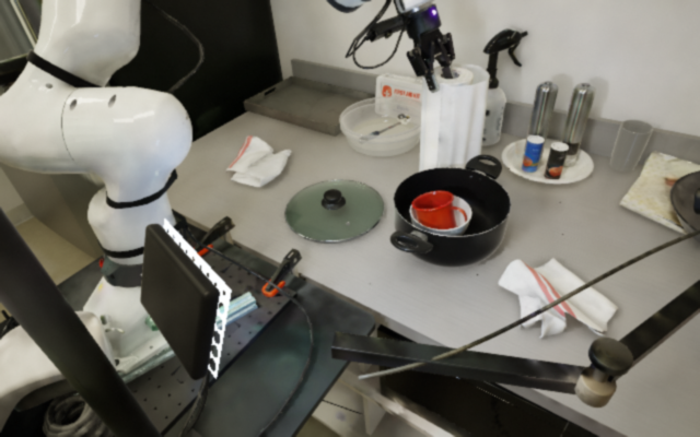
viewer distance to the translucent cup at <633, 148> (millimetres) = 1082
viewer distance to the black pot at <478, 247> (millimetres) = 861
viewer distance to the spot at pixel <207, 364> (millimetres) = 346
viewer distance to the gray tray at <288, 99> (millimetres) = 1623
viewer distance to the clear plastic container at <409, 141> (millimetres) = 1253
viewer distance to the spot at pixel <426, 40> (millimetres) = 934
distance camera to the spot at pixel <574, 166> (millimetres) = 1167
